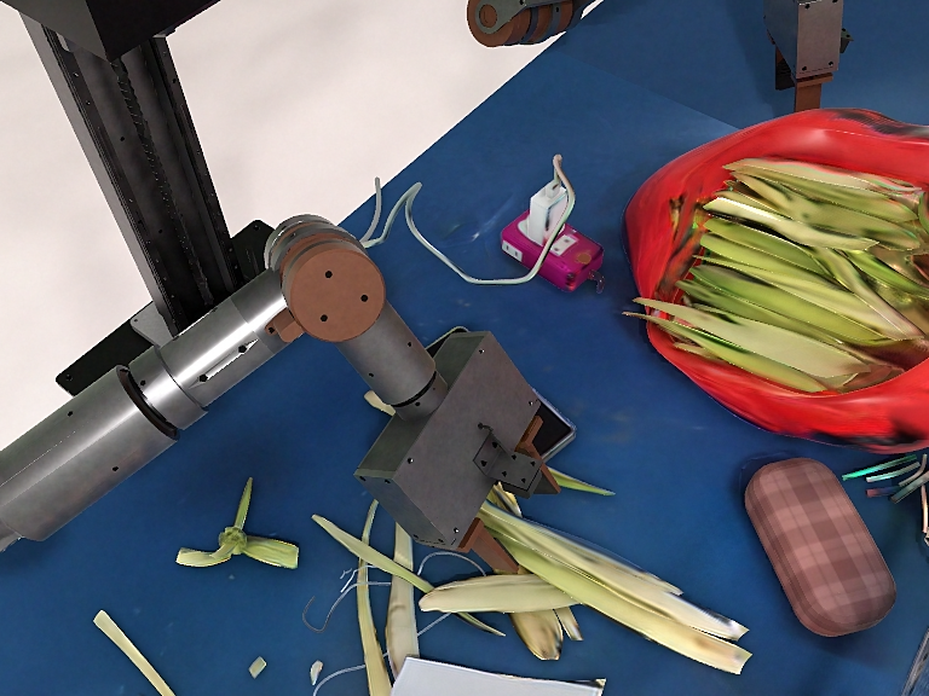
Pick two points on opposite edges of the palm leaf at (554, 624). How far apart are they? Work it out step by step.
True span ≈ 4.7 cm
Endpoints: (522, 640), (573, 615)
Span in pixels = √((573 − 522)² + (640 − 615)²) = 57 px
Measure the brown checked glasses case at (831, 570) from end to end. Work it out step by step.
True span ≈ 14.5 cm
Endpoints: (777, 461), (861, 630)
Span in pixels = √((861 − 777)² + (630 − 461)²) = 189 px
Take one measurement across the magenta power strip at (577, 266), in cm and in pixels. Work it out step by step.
True span ≈ 6.4 cm
Endpoints: (563, 291), (593, 240)
Span in pixels = √((593 − 563)² + (291 − 240)²) = 59 px
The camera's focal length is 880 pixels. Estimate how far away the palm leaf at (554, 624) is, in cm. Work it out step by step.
Depth = focal length × true span / span in pixels = 880 × 4.7 / 57 = 72.6 cm
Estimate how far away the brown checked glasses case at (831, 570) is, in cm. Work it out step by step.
Depth = focal length × true span / span in pixels = 880 × 14.5 / 189 = 67.5 cm
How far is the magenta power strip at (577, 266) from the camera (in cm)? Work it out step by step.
Depth = focal length × true span / span in pixels = 880 × 6.4 / 59 = 95.5 cm
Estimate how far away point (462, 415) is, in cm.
64.7
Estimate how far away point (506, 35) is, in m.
0.94
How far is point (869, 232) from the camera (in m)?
0.87
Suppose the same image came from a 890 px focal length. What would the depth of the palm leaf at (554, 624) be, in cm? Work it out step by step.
Depth = focal length × true span / span in pixels = 890 × 4.7 / 57 = 73.4 cm
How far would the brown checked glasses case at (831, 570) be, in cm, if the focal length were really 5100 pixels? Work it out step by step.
Depth = focal length × true span / span in pixels = 5100 × 14.5 / 189 = 391.3 cm
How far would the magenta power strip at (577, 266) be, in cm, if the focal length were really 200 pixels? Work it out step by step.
Depth = focal length × true span / span in pixels = 200 × 6.4 / 59 = 21.7 cm
